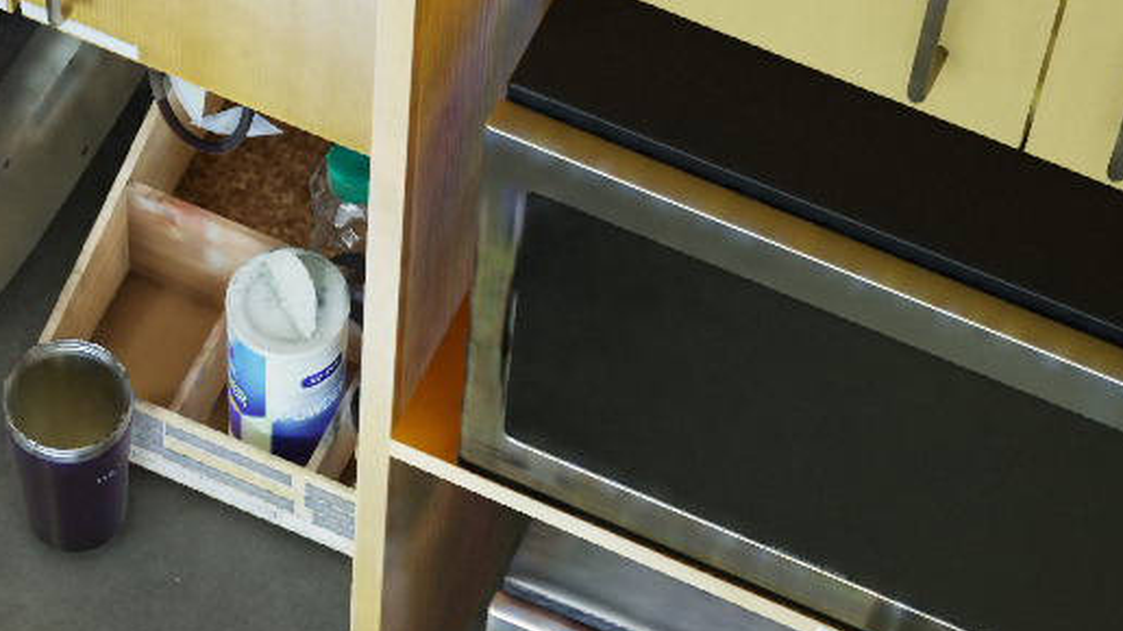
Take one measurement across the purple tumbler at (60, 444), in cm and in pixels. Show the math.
Real size ~ 7.7 cm
Edge pixels: (8, 444), (130, 444)
Size in the image = 130 - 8 = 122 px
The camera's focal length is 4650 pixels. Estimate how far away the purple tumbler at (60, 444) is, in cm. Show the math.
Distance from the camera = focal length * real size / size in the image = 4650 * 7.7 / 122 = 293.5 cm
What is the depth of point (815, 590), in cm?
239.5
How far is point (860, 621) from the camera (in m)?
2.399
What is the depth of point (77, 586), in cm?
304.3
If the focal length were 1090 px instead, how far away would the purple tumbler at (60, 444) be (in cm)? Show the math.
Distance from the camera = focal length * real size / size in the image = 1090 * 7.7 / 122 = 68.8 cm
